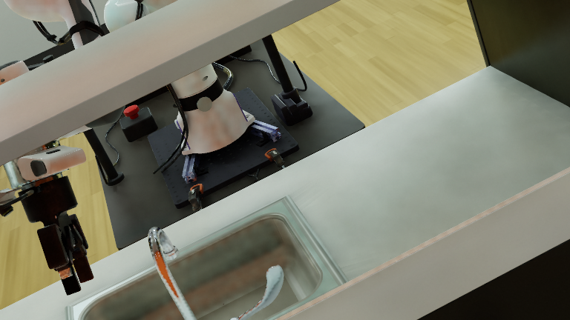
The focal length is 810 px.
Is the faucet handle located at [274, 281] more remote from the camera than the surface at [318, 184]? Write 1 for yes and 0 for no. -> 0
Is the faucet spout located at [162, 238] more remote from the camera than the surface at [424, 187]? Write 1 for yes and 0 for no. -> 0
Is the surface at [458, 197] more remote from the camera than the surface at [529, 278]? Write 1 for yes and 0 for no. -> 1
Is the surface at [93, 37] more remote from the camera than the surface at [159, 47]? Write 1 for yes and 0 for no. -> 1
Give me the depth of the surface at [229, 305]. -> Approx. 5.1 ft
